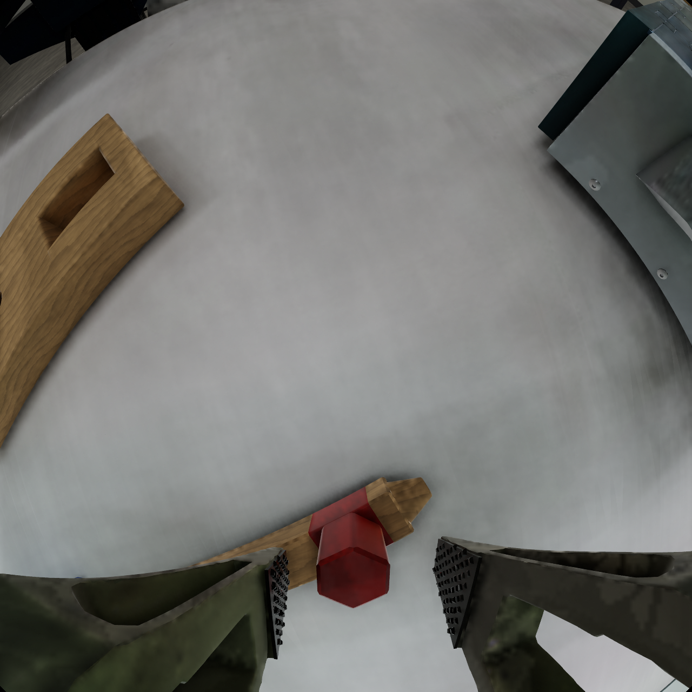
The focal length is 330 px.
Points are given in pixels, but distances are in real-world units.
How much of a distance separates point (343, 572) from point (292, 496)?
5.0 centimetres

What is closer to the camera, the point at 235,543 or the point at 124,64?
the point at 235,543

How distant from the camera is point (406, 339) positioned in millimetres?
116

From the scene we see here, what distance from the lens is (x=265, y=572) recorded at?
0.052 m

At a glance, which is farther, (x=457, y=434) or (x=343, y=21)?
(x=343, y=21)

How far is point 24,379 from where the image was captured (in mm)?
103

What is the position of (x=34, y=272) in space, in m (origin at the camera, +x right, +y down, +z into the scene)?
(-0.126, -0.030, 0.092)

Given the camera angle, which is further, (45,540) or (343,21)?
(343,21)

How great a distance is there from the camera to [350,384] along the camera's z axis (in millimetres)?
114

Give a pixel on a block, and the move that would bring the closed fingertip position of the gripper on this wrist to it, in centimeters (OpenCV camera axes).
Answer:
[55, 290], offset (-11.4, -7.6, 2.0)

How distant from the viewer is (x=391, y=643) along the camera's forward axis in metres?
0.104

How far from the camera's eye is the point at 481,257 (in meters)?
0.119

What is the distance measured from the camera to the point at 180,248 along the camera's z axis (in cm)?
11.9

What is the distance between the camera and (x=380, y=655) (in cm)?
10.3

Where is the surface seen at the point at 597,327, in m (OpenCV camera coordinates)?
(0.109, -0.008, 0.116)

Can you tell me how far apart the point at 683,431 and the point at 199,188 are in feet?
0.890

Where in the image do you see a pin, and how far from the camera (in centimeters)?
[358,554], 6.4 centimeters

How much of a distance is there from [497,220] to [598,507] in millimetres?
136

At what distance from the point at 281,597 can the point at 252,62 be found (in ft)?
0.735
